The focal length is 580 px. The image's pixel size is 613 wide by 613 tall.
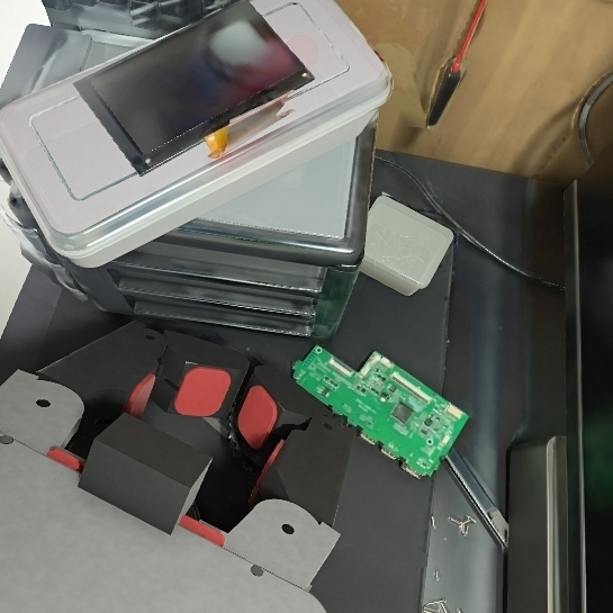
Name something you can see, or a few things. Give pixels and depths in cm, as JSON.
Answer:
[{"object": "green circuit board", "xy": [369, 404], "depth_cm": 42.3}, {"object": "black screen panel", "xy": [245, 83], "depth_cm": 27.7}, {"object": "small translucent box", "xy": [405, 268], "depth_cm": 42.7}]

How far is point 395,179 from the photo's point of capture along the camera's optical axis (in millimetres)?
510

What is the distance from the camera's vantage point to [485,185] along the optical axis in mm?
517

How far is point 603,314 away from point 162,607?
0.901 ft

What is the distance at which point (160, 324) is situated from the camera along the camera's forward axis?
444mm

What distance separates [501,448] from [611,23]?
11.89 inches

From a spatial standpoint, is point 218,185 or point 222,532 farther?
point 218,185

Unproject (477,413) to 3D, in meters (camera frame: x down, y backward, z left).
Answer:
(0.082, -0.442, -0.132)

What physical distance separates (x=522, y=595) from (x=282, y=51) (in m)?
0.356

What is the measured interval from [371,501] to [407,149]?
11.88 inches

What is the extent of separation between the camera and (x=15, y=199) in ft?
0.973

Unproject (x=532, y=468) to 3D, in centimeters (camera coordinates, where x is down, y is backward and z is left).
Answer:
(10.8, -38.5, -15.1)

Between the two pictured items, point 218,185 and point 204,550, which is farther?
point 218,185

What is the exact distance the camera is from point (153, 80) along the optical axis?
0.902 feet

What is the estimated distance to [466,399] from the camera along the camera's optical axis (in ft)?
1.461

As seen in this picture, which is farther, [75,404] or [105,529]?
[75,404]

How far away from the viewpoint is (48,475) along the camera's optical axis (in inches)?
8.70

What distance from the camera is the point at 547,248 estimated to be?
19.65 inches
